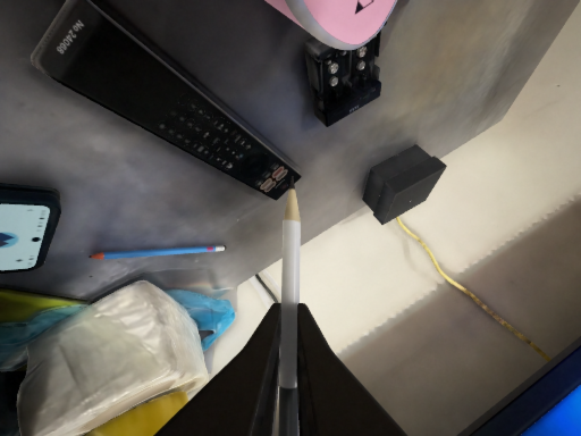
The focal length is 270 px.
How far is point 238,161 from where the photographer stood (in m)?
0.258

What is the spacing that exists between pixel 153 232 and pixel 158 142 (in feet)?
0.368

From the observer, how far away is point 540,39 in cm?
41.5

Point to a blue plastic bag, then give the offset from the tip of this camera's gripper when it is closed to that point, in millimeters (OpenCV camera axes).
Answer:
(15,348), offset (-290, 99, 183)

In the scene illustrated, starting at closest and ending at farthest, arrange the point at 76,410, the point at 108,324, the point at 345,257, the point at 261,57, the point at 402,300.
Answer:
the point at 261,57 < the point at 76,410 < the point at 108,324 < the point at 402,300 < the point at 345,257

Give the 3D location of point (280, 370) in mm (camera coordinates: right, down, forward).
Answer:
(-4, 57, 102)

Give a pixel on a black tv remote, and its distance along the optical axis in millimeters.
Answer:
[115, 72], 157 millimeters

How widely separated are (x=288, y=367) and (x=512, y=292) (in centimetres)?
50.9

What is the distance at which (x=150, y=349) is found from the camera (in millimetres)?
278

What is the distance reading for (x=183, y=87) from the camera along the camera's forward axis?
0.600 ft

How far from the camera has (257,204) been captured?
0.353m

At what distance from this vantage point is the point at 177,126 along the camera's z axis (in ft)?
0.659

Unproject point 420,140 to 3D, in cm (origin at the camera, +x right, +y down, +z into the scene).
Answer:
(21.6, -13.0, 45.7)

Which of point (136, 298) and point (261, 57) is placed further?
point (136, 298)

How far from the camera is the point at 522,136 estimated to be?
580mm

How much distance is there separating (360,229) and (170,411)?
411 millimetres

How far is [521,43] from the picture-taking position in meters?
0.396

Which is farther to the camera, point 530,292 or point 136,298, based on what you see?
point 530,292

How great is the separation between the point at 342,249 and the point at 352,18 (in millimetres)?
428

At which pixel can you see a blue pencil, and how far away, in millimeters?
[184, 250], 335 millimeters
